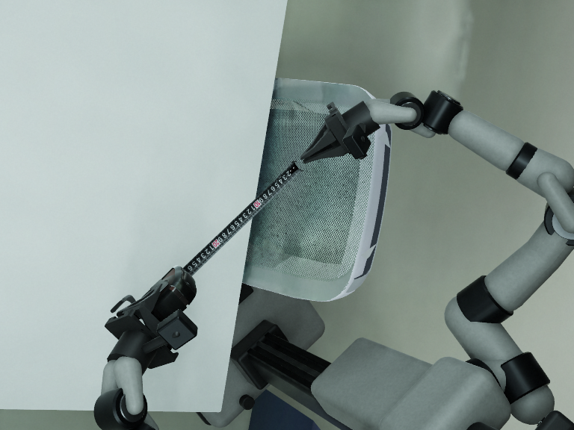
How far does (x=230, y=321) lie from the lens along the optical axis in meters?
1.453

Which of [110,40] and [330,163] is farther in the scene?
[330,163]

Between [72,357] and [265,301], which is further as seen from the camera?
[265,301]

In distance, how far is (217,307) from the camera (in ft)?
4.716

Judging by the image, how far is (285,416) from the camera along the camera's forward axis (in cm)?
209.6

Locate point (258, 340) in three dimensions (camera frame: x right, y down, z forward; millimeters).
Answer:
(-83, 363, 1985)

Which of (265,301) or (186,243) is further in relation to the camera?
(265,301)

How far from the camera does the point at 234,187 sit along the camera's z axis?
1.438 m

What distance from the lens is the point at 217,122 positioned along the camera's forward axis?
141.1 cm

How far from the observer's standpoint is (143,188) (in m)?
1.350

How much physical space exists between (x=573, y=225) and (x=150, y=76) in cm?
81.9

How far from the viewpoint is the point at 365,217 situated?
52.17 inches

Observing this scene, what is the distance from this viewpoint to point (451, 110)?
116.5 centimetres

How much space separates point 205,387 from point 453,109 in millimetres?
756

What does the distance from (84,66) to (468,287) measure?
82.3 centimetres

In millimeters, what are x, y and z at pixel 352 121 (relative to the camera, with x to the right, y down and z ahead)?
(112, -161, 1173)

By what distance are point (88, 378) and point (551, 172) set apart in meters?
0.926

